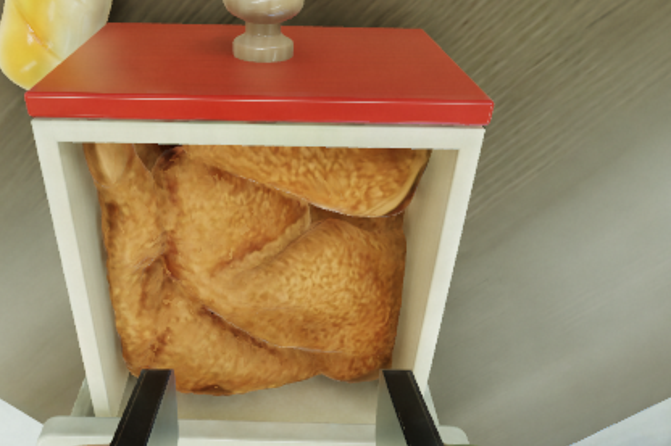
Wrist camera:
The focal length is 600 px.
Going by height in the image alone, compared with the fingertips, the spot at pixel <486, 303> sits higher.
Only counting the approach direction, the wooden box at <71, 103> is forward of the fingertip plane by 1.0 in.
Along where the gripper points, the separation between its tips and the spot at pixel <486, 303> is 5.8 in.
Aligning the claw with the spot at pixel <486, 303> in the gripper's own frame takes 4.1 in to the right and 1.5 in down.
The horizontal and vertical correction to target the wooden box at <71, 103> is 2.0 in to the left and 2.6 in up.
